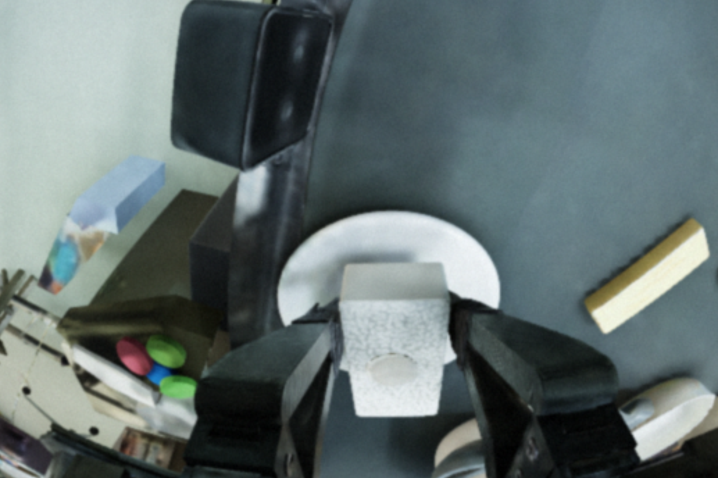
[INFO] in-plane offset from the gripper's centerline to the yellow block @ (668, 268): Right 142 millimeters and up 6 millimeters.
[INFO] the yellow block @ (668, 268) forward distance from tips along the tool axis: 9 millimeters.
